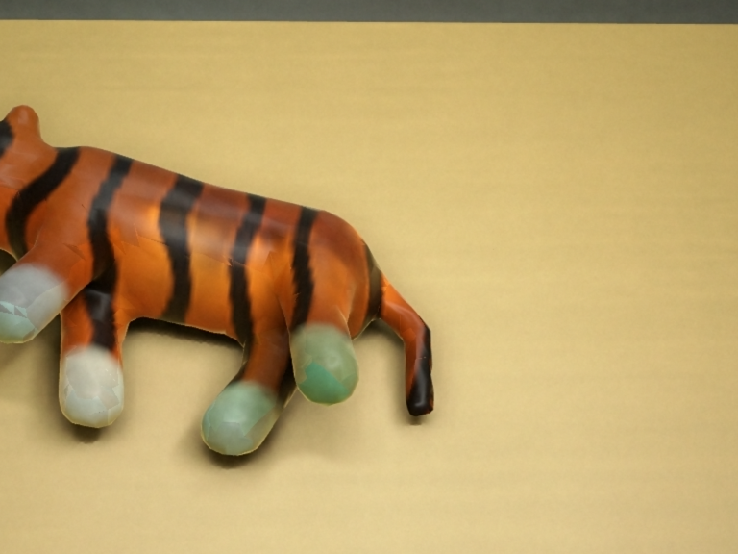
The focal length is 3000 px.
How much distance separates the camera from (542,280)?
486 millimetres

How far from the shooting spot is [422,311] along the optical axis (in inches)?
18.80

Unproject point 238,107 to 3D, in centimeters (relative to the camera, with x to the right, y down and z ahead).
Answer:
(-2.2, -2.9, 51.0)

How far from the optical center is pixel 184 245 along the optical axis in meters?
0.456

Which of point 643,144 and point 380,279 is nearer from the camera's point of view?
point 380,279

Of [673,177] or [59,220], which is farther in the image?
[673,177]

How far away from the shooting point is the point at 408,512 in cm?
44.5

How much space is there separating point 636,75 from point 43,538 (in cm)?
15.2

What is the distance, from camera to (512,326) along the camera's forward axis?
47.7 centimetres

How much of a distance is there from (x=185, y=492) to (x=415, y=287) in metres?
0.060

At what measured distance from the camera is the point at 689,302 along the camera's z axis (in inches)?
19.12

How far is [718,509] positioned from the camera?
452 mm

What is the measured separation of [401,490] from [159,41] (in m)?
0.111

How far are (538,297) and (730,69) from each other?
2.89 inches

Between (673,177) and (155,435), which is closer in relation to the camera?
(155,435)

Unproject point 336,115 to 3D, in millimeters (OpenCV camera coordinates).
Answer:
(-5, -27, 511)

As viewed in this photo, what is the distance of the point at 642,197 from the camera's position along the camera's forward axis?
1.652 feet

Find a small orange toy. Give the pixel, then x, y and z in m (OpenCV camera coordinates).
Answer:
(246, 274), at (-0.019, 0.000, 0.457)
